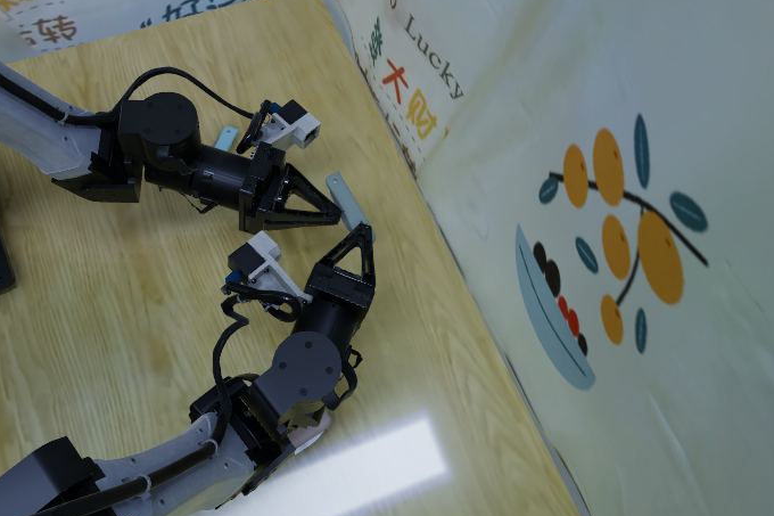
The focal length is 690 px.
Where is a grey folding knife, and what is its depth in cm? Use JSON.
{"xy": [351, 213], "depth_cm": 73.6}
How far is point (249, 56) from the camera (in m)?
1.016
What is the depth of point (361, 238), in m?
0.724
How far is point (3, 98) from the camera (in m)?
0.577
